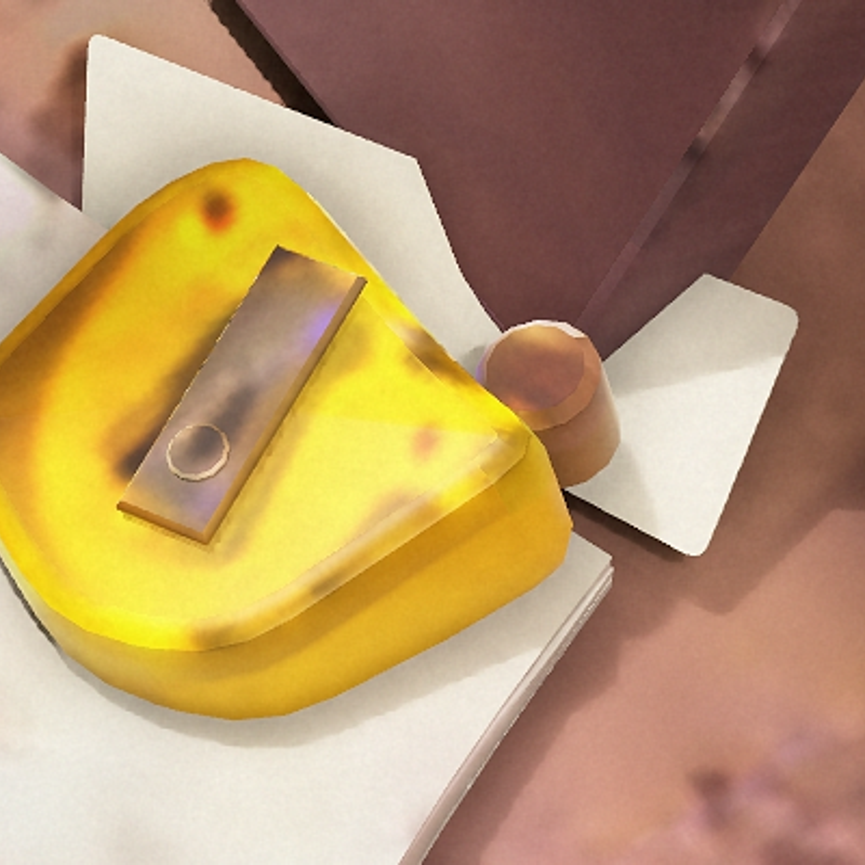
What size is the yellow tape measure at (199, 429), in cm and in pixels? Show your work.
Real size ≈ 6.3 cm
Edge pixels: (13, 329), (514, 598)
Size in pixels = sqrt((514 - 13)^2 + (598 - 329)^2) = 569 px
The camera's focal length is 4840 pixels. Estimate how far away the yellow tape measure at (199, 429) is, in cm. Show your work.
Distance = focal length * real size / size in pixels = 4840 * 6.3 / 569 = 53.6 cm
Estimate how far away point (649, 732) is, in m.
0.54
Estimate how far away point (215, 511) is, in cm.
51.4
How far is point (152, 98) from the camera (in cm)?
55.7
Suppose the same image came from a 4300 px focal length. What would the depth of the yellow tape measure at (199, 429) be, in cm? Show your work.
Distance = focal length * real size / size in pixels = 4300 * 6.3 / 569 = 47.6 cm
